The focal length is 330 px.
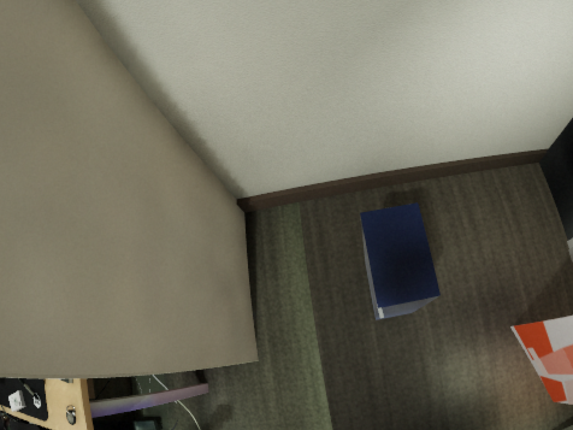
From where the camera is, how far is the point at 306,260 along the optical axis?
4.551 ft

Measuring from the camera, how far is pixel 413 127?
1050mm

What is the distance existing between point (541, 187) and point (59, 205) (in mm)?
1778

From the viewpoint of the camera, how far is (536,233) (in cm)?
115.1

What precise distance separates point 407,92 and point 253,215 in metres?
0.905

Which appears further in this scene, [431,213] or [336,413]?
[431,213]

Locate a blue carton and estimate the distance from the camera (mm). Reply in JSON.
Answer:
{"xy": [409, 270], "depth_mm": 717}

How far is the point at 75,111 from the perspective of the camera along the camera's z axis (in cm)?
54.5

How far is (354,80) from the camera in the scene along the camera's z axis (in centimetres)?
84.1

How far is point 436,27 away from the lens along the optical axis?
2.142 ft

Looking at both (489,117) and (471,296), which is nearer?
(489,117)

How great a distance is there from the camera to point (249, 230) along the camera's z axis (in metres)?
1.508

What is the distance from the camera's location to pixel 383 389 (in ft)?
3.648

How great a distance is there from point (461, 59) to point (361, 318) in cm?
101.2

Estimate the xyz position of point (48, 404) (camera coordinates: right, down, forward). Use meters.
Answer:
(-0.702, 0.503, 0.644)

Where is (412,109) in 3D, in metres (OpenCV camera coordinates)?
(0.396, -0.349, 0.959)

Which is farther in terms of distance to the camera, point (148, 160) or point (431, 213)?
point (431, 213)

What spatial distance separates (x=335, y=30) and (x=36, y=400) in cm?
128.3
